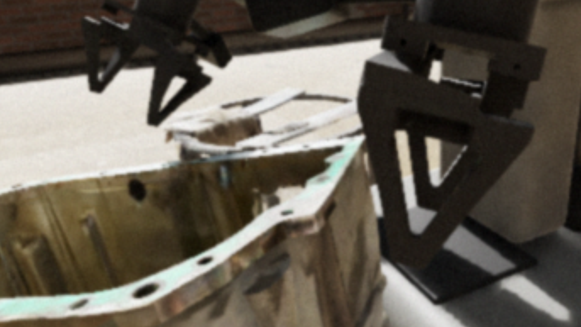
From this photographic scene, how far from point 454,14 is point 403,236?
0.098 metres

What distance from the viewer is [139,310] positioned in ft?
0.715

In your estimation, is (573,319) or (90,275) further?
(90,275)

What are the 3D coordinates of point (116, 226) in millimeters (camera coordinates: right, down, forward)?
(-157, 58, 491)

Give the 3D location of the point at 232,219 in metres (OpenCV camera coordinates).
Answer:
(-0.048, 0.049, 0.450)

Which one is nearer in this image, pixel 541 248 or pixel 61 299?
pixel 61 299

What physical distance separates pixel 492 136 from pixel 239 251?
13.3 centimetres

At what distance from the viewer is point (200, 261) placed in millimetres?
247

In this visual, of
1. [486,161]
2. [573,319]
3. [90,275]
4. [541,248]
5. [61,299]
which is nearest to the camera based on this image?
[486,161]

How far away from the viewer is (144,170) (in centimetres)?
46.1

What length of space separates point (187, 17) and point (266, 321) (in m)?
0.393

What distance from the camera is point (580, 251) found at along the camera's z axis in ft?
1.840

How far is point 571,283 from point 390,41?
1.483 ft

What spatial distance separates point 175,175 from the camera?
0.456 m

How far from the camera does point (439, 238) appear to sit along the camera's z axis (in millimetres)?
202

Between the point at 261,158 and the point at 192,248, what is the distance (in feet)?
0.404

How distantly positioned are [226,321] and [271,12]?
153 millimetres

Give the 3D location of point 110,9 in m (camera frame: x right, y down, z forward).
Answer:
(-0.186, -0.164, 0.573)

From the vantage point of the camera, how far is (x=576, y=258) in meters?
0.549

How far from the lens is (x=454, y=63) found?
58.7 centimetres

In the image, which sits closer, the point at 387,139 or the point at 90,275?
the point at 387,139

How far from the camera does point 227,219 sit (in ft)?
1.476

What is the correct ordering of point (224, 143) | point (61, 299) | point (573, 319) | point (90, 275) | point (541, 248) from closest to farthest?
point (61, 299) → point (573, 319) → point (90, 275) → point (541, 248) → point (224, 143)
